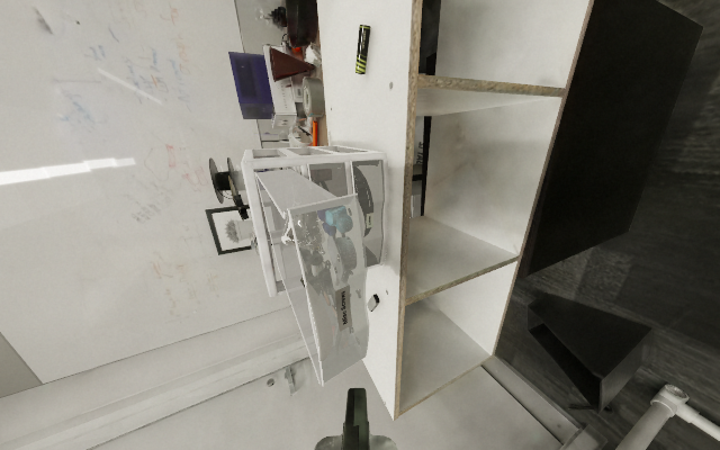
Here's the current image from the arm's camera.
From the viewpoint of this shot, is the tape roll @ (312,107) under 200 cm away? Yes
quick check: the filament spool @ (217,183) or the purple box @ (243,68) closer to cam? The purple box
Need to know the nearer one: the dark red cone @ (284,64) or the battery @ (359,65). The battery
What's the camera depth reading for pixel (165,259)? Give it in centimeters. 113.8 cm
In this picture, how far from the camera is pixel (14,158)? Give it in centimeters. 82.9 cm
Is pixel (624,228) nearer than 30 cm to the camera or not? No
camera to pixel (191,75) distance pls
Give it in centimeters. 96.5 cm
